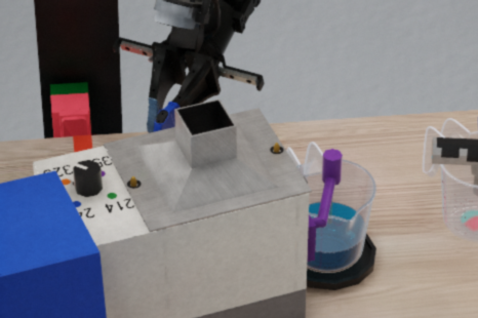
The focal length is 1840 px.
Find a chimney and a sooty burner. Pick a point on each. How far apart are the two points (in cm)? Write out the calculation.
Chimney: pixel (239, 164), depth ≈ 170.1 cm
Sooty burner: pixel (473, 153), depth ≈ 186.0 cm
Gap across the image ≈ 23.0 cm
Depth gap = 186.0 - 170.1 = 15.9 cm
Distance = √(gap across the image² + depth gap²) = √(23.0² + 15.9²) = 28.0 cm
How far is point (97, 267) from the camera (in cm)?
153.7
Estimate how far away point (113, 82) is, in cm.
208.1
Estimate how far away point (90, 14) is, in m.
2.006
